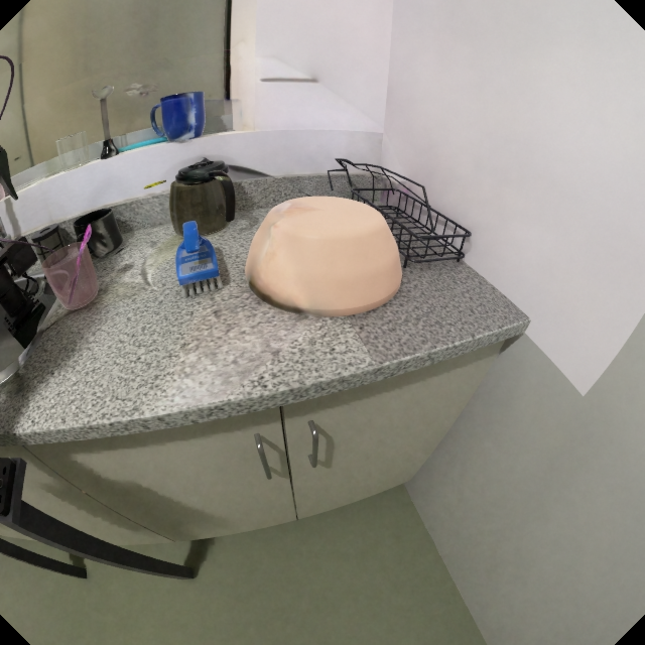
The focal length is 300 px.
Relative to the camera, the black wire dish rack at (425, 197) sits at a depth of 49 cm.
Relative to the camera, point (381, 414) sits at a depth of 48 cm.
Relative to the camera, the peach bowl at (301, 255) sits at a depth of 38 cm.
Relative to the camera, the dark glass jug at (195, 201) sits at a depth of 55 cm.
